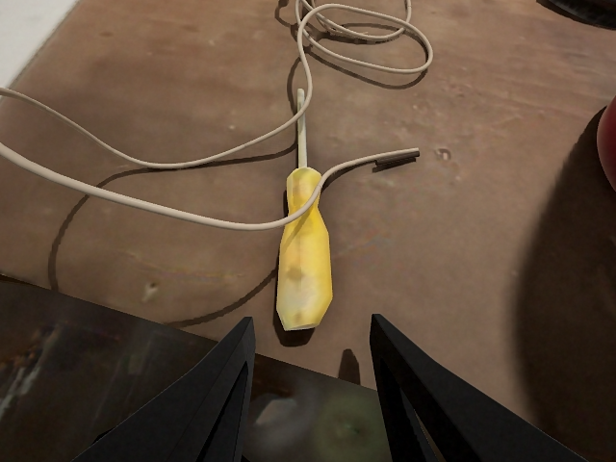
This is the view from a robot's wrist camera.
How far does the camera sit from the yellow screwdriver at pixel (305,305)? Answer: It's about 4.3 inches away.
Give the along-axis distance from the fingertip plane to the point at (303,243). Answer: That'd be 1.0 inches.
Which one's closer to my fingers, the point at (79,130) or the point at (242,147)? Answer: the point at (242,147)
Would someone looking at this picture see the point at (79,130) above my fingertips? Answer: Yes.
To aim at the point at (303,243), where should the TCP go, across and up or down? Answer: Shift 0.1 inches to the left and 0.8 inches up.
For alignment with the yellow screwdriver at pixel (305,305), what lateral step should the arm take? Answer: Roughly 0.1 inches to the left.
